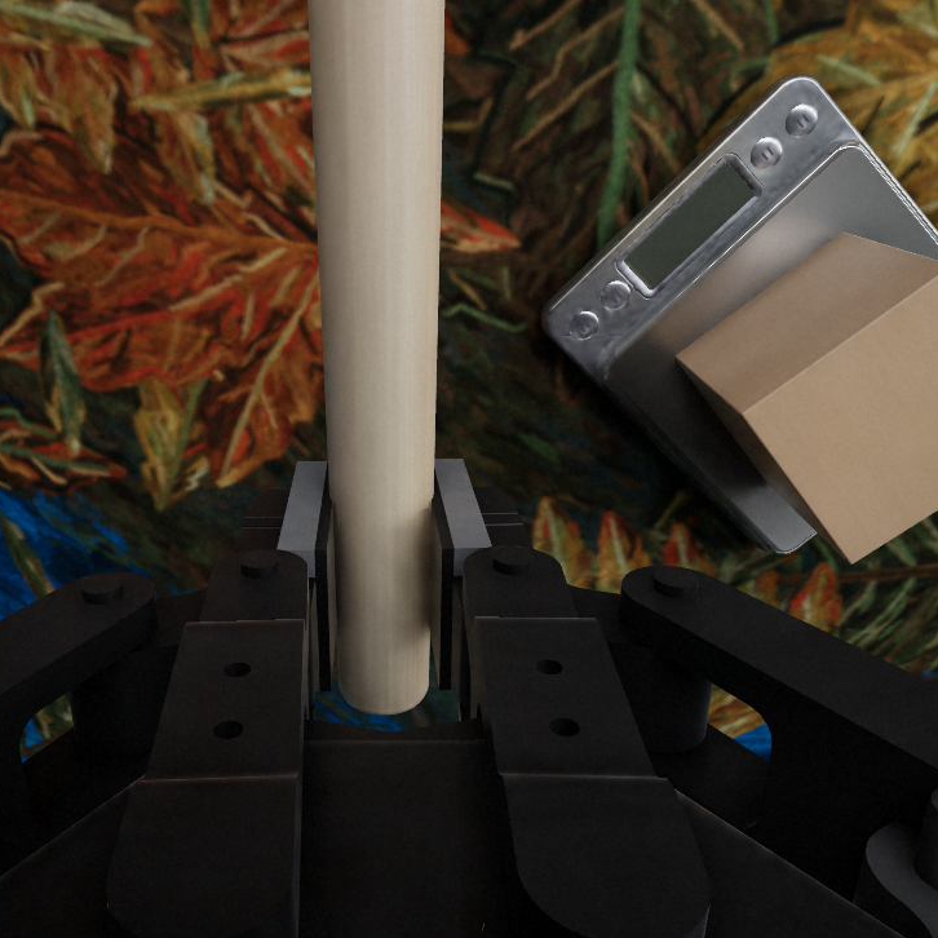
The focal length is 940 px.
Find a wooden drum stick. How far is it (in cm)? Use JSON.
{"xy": [370, 441], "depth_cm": 12.9}
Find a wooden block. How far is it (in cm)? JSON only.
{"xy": [799, 384], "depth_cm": 24.6}
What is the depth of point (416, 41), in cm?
10.7
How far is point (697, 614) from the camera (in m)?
0.104
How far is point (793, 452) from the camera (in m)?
0.254
